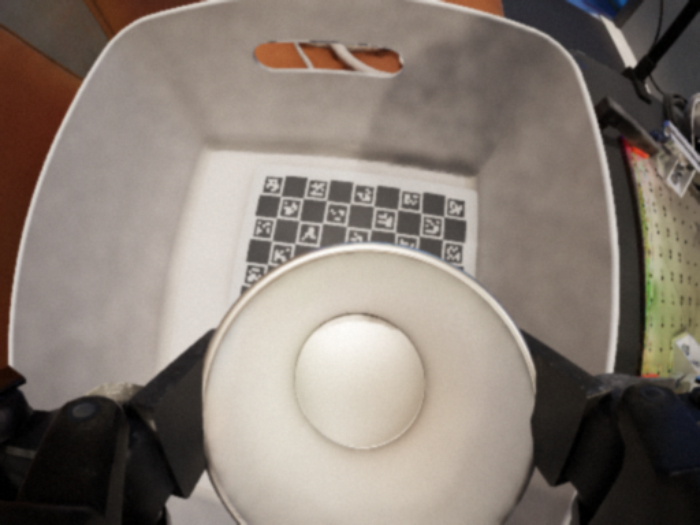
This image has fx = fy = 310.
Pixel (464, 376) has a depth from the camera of 8 cm.
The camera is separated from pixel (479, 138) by 22 cm.
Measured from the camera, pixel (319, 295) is 8 cm away.
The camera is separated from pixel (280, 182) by 26 cm.
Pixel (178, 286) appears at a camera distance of 25 cm.
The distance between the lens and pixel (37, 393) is 10 cm.
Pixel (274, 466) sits 7 cm from the camera.
